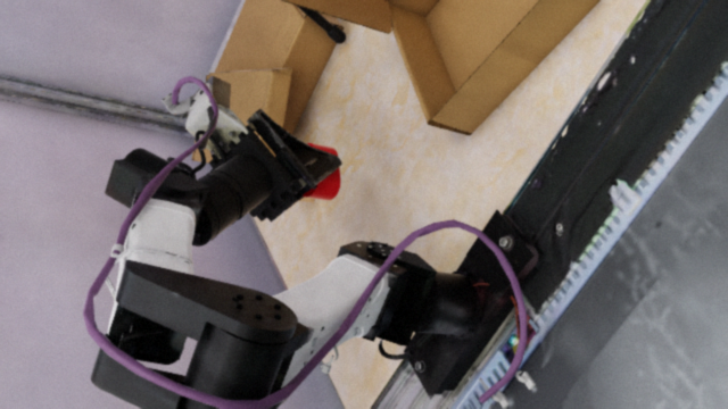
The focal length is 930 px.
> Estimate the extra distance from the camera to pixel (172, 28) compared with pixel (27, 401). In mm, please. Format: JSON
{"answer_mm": 515}
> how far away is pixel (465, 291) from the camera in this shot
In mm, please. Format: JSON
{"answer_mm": 912}
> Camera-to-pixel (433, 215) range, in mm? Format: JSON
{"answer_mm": 1047}
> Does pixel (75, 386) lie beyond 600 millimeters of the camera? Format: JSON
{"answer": true}
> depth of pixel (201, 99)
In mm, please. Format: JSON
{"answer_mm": 980}
